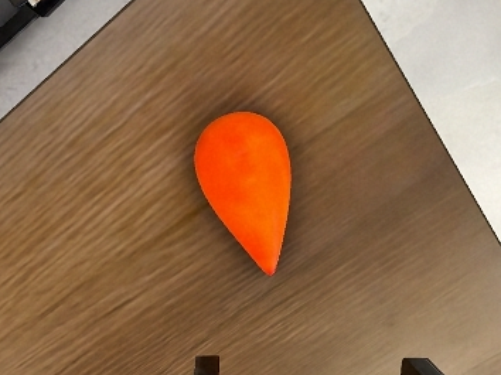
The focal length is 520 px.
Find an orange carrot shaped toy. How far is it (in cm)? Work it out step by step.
Position in the image: (261, 181)
Edge pixels: (242, 112), (242, 245)
Size in the image = 245 - 112 = 133 px
Real size ≈ 5.8 cm
Distance from the camera = focal length × real size / size in the image = 520 × 5.8 / 133 = 22.7 cm
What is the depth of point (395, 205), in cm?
25.0
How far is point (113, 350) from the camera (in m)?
0.27
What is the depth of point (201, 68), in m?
0.22
